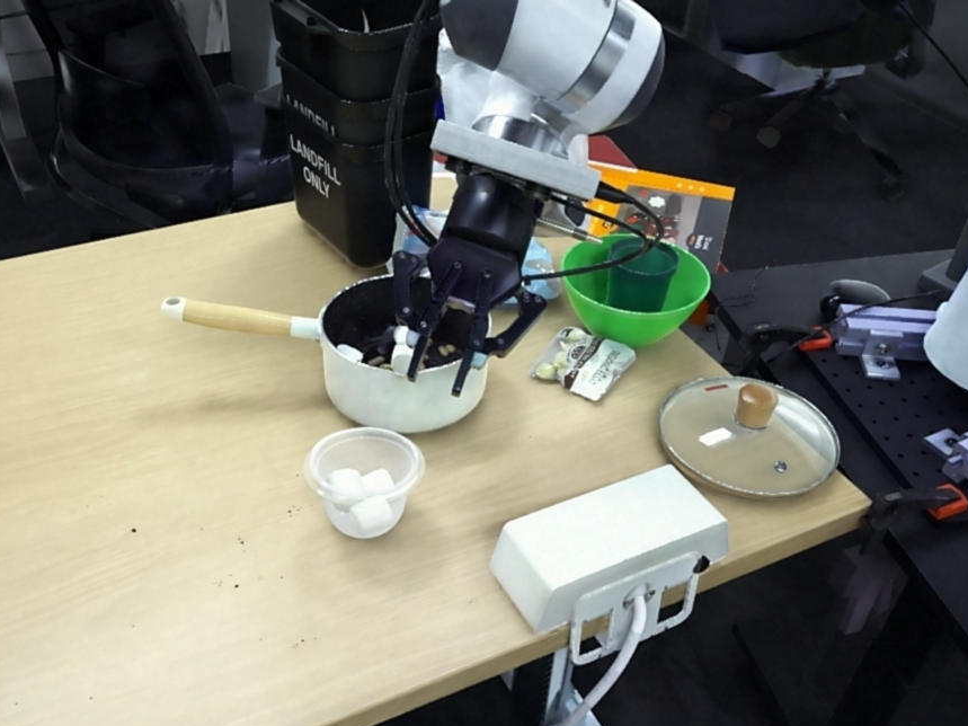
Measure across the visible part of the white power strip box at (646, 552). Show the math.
Real size ≈ 18.4 cm
Edges: (515, 605), (727, 520)
Apparent size = √((727 − 515)² + (605 − 520)²) = 228 px
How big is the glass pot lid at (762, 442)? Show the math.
Real size ≈ 16.9 cm
Edges: (658, 416), (838, 461)
Apparent size = √((838 − 658)² + (461 − 416)²) = 186 px
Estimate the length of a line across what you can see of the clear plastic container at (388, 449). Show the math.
Real size ≈ 9.1 cm
Edges: (312, 448), (405, 503)
Apparent size = √((405 − 312)² + (503 − 448)²) = 108 px
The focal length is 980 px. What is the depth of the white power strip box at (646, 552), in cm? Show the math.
Distance = focal length × real size / apparent size = 980 × 18.4 / 228 = 79.1 cm
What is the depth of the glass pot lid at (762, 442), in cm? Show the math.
Distance = focal length × real size / apparent size = 980 × 16.9 / 186 = 89.0 cm
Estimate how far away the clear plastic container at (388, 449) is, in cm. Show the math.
Distance = focal length × real size / apparent size = 980 × 9.1 / 108 = 82.6 cm
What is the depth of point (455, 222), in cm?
80.8
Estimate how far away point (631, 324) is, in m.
0.99
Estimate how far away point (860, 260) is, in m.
1.24
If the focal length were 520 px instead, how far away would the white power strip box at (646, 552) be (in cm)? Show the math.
Distance = focal length × real size / apparent size = 520 × 18.4 / 228 = 42.0 cm
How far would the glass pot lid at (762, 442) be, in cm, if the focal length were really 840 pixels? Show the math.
Distance = focal length × real size / apparent size = 840 × 16.9 / 186 = 76.3 cm
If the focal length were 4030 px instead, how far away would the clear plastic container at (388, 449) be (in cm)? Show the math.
Distance = focal length × real size / apparent size = 4030 × 9.1 / 108 = 339.6 cm
